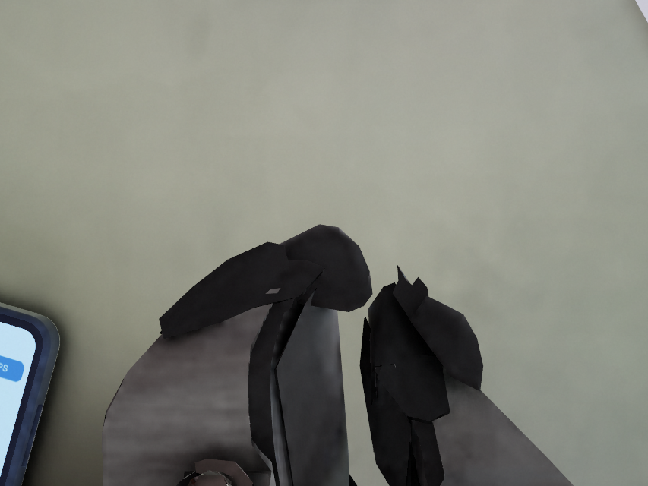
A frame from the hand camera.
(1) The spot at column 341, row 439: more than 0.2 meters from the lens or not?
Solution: nope
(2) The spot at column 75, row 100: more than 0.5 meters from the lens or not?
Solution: nope
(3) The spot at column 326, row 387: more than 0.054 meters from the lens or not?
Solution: yep
